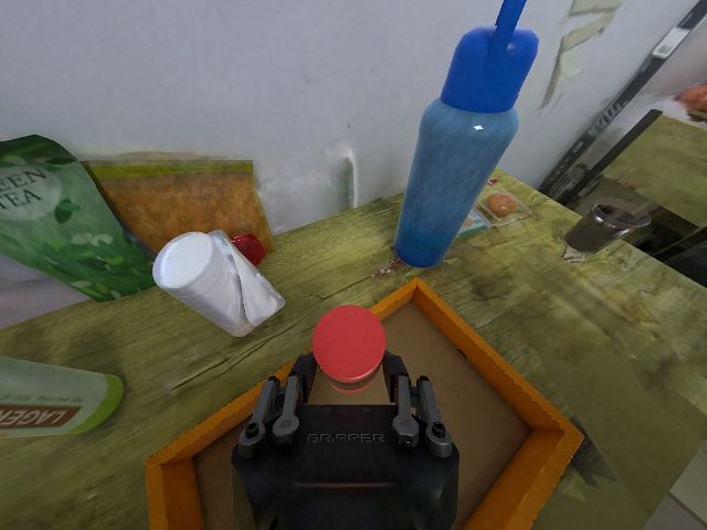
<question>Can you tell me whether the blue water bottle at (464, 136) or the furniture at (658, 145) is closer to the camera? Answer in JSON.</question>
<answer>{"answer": "blue water bottle"}</answer>
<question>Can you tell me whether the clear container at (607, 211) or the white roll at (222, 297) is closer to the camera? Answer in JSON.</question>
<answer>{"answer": "white roll"}</answer>
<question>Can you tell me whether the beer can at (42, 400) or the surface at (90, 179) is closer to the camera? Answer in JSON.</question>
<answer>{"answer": "beer can at (42, 400)"}</answer>
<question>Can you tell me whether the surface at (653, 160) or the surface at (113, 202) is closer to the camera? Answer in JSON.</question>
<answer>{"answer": "surface at (113, 202)"}</answer>
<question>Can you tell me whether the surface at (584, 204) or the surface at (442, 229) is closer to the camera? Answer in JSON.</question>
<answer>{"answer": "surface at (442, 229)"}</answer>
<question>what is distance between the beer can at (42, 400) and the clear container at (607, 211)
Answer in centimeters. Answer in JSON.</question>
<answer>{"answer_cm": 86.5}</answer>
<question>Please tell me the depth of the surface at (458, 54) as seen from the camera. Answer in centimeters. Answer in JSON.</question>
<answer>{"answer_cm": 19.5}</answer>
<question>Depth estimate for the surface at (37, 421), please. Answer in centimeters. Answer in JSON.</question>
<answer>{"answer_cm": 20.6}</answer>
